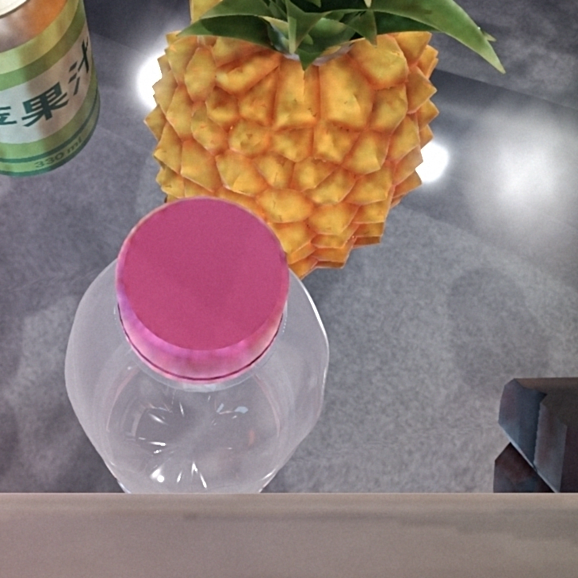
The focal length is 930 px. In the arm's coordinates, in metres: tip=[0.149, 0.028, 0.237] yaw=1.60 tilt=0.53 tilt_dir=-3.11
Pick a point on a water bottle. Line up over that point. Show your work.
Water bottle: at (243, 368)
Going straight down, the gripper lands at: (177, 531)
Error right in the picture: about 0.014 m
Error up in the picture: about 0.021 m
Picture right, in the arm's axes = (cos(yaw), sin(yaw)) = (cos(1.60), sin(1.60)) = (-0.029, 1.000)
Picture up, in the arm's axes = (-sin(yaw), cos(yaw)) = (-1.000, -0.029)
Move = error right * picture right + error up * picture up = 0.014 * (-0.029, 1.000) + 0.021 * (-1.000, -0.029) = (-0.021, 0.013) m
Goal = tip + move = (0.149, 0.028) + (-0.021, 0.013) = (0.128, 0.041) m
Distance to move = sqrt((-0.021)^2 + 0.013^2) = 0.025 m
Already lined up (within 0.02 m)? 0.025 >= 0.02, so no
